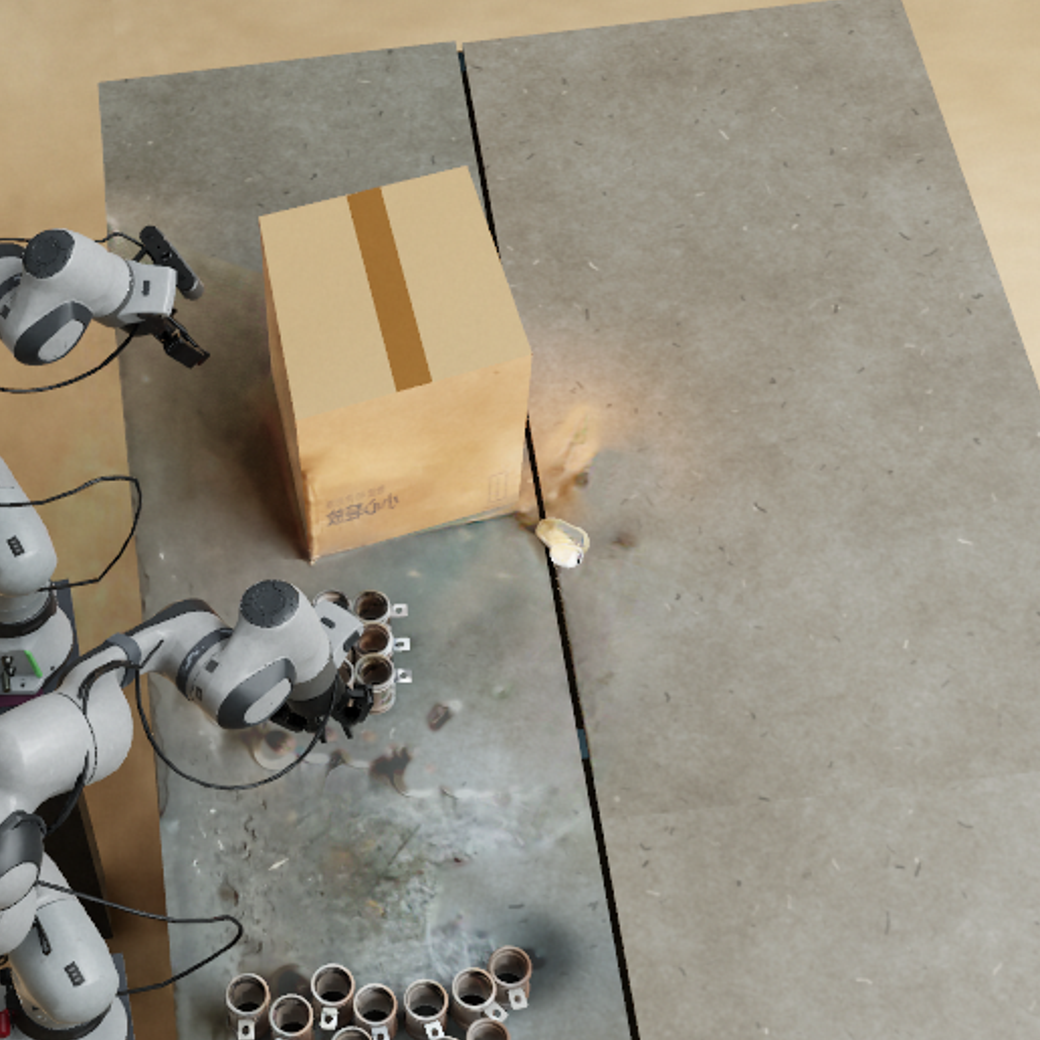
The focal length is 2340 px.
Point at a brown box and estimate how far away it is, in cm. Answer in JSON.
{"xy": [400, 376], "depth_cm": 322.3}
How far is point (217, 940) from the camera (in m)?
3.20
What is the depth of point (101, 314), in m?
3.02
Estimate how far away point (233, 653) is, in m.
2.73
